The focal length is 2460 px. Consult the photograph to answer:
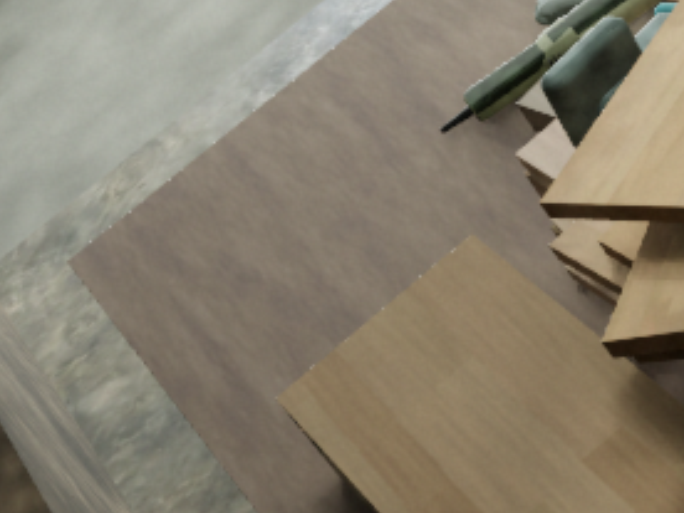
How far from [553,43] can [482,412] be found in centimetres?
66.3

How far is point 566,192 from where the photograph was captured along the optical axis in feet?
5.74

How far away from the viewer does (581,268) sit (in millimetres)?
1939

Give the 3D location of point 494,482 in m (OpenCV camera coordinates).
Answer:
(0.125, 0.186, 2.017)

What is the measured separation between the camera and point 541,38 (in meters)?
2.66

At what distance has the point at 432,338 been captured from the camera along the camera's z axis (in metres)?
2.22

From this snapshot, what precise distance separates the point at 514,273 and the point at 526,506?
30.9 centimetres

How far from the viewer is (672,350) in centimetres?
168.0

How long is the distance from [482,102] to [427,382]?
0.55 meters

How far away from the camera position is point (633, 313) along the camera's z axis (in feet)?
5.55

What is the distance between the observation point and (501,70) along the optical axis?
8.735ft

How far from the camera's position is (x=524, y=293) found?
218.7cm

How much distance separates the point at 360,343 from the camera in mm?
2274

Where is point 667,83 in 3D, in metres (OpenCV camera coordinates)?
(0.237, -0.126, 1.781)

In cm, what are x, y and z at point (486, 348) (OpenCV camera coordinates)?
(12.8, 8.1, 215.8)
